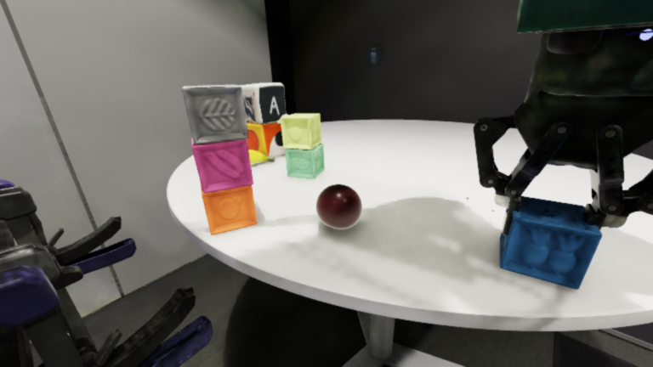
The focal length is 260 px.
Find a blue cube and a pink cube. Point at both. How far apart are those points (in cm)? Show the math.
Blue cube: pixel (537, 233), depth: about 21.5 cm
Pink cube: pixel (224, 166), depth: about 28.4 cm
Gap across the image: about 28.9 cm
Depth gap = 28.4 - 21.5 = 6.9 cm
Straight-line distance = sqrt(gap across the image^2 + depth gap^2) = sqrt(28.9^2 + 6.9^2) = 29.7 cm
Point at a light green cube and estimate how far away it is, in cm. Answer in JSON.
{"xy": [305, 126], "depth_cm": 43.7}
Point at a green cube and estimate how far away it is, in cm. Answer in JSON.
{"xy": [298, 159], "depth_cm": 46.4}
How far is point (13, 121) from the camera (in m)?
0.833
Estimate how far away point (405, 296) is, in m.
0.213
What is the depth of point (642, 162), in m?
0.510
